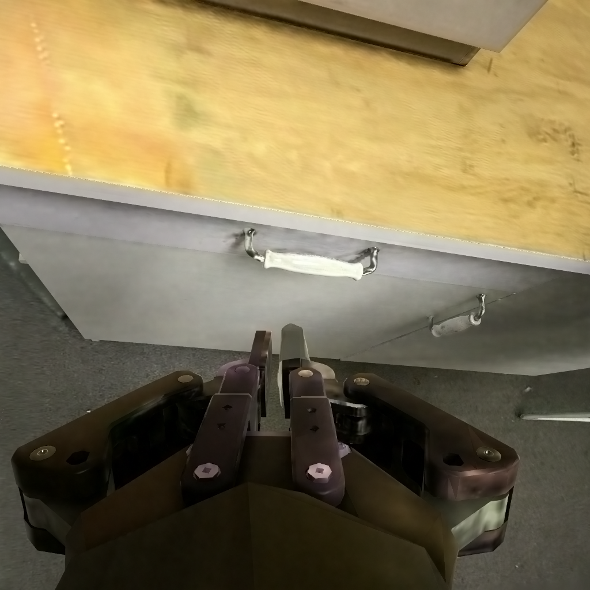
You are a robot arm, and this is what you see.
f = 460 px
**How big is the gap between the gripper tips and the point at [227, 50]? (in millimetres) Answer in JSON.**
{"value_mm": 291}

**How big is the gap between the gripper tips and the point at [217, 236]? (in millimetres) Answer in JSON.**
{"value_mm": 268}

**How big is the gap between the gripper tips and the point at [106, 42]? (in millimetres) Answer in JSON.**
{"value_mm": 296}

